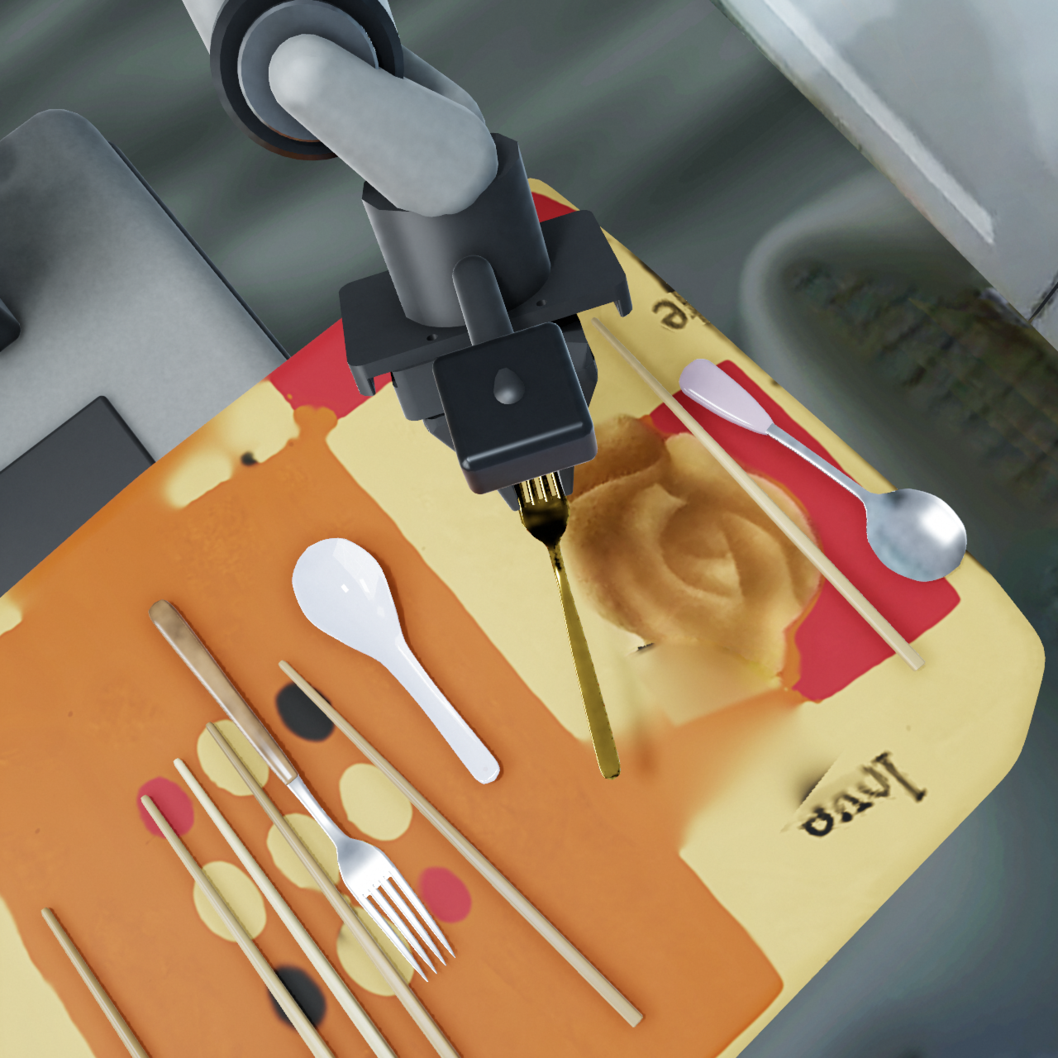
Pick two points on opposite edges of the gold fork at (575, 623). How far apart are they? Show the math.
True size ≈ 11.9 cm
Edges: (541, 499), (617, 776)
Size in pixels = √((617 - 541)² + (776 - 499)²) = 287 px
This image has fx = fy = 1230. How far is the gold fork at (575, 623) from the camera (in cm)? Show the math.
Depth = focal length × true size / size in pixels = 1230 × 11.9 / 287 = 51.0 cm
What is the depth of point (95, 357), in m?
1.043
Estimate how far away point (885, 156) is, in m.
1.096
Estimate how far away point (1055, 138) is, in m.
0.887
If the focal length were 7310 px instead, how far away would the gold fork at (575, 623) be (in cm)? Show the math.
Depth = focal length × true size / size in pixels = 7310 × 11.9 / 287 = 303.1 cm
